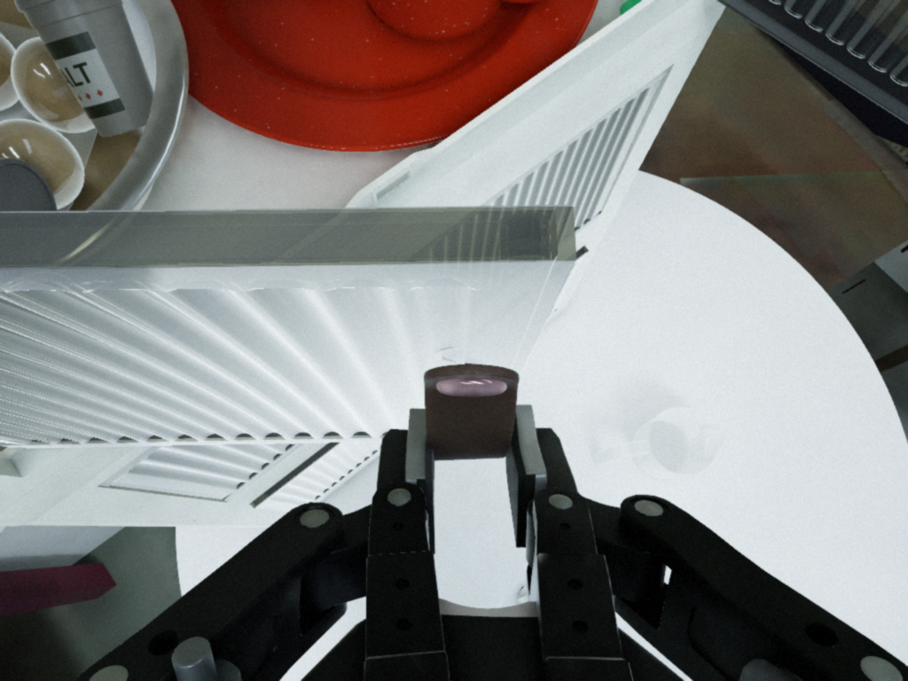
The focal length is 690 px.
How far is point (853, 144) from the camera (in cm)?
121.3
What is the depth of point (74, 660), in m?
1.470
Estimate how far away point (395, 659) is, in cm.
10.1
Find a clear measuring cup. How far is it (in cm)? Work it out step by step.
Position in the image: (684, 438)
Endpoints: (646, 422), (679, 476)
Apparent size = √((679 - 646)² + (476 - 422)²) = 63 px
Real size ≈ 7.7 cm
Depth = focal length × real size / apparent size = 690 × 7.7 / 63 = 84.3 cm
